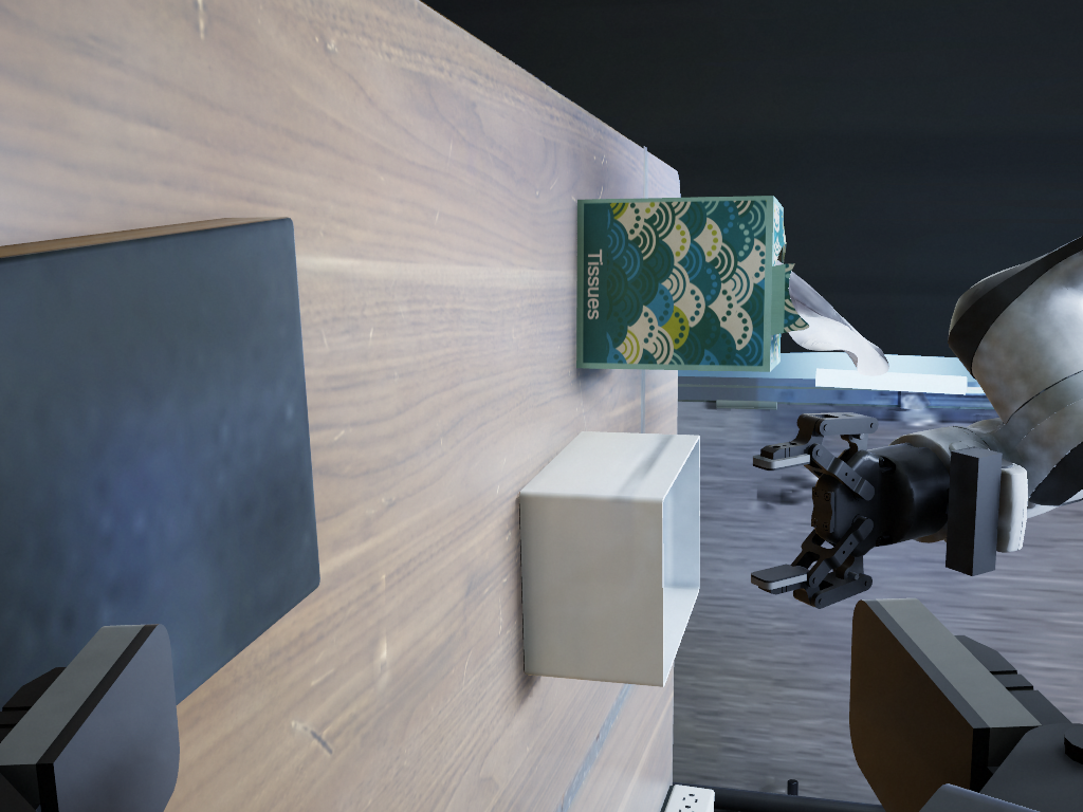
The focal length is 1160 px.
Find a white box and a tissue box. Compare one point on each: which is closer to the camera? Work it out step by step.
White box: at (603, 498), depth ~ 63.4 cm
Tissue box: at (700, 277), depth ~ 74.5 cm
Comparison: 63.4 < 74.5
Closer to the camera: white box
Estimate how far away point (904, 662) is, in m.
0.127
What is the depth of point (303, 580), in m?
0.346
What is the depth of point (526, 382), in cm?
65.8
